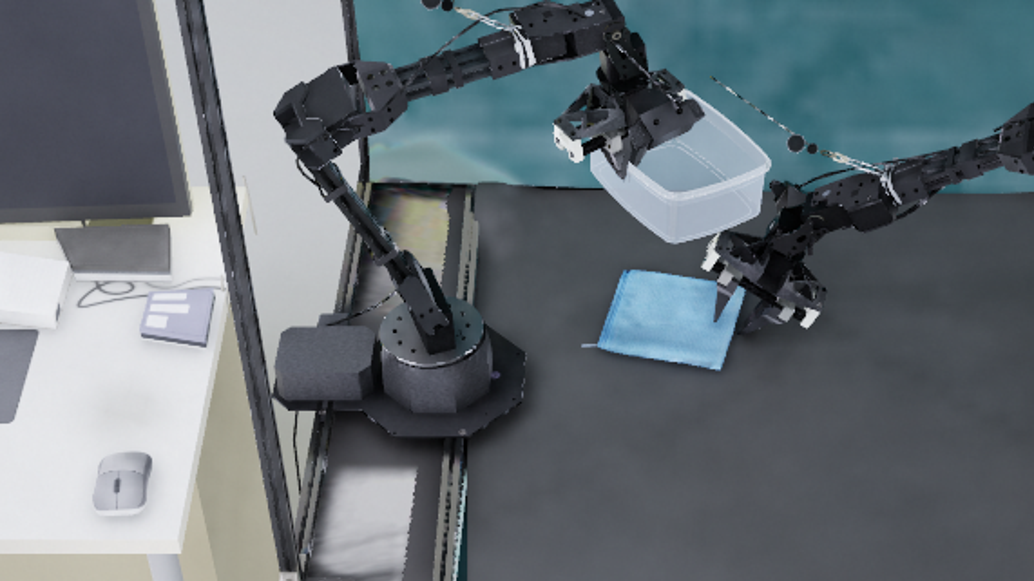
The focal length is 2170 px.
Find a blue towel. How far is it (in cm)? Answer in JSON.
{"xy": [679, 319], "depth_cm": 268.3}
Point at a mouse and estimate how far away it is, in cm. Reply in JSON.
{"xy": [120, 484], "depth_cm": 248.7}
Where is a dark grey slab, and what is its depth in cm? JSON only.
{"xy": [96, 259], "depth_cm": 279.4}
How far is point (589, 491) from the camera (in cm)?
248.3
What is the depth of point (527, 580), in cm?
238.7
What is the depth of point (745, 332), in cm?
266.3
